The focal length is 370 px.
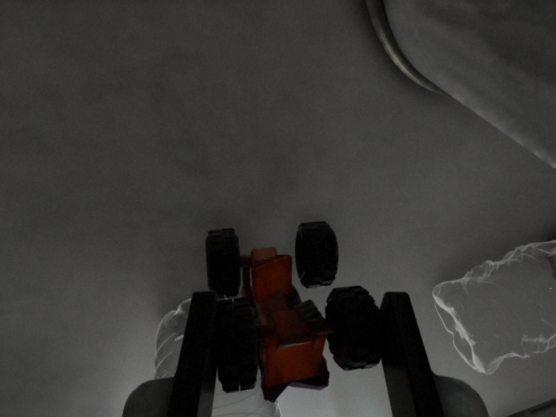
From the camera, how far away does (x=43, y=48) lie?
0.397 ft

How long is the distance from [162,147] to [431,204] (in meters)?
0.145

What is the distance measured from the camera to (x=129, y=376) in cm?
25.2

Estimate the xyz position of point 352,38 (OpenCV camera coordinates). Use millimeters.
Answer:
(28, -64, 140)

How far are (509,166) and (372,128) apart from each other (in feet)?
0.297

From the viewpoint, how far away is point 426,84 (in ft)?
0.490

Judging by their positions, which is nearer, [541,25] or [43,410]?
[541,25]

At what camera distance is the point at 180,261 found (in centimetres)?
19.4

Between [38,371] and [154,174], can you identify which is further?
[38,371]

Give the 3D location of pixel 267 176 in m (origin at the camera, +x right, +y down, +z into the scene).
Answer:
(-0.005, -0.015, 0.172)

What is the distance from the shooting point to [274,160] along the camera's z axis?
0.167 metres

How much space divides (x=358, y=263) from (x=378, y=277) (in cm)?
2.4

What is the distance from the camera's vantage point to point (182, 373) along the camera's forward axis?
97 millimetres

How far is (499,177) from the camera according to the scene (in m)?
0.206

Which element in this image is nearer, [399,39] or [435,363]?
[399,39]

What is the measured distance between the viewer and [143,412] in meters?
0.093

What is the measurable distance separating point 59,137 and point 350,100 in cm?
11.5

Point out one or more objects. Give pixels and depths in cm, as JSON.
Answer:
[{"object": "water bottle", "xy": [498, 328], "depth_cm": 21.6}, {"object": "toy truck", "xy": [291, 350], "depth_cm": 12.5}]
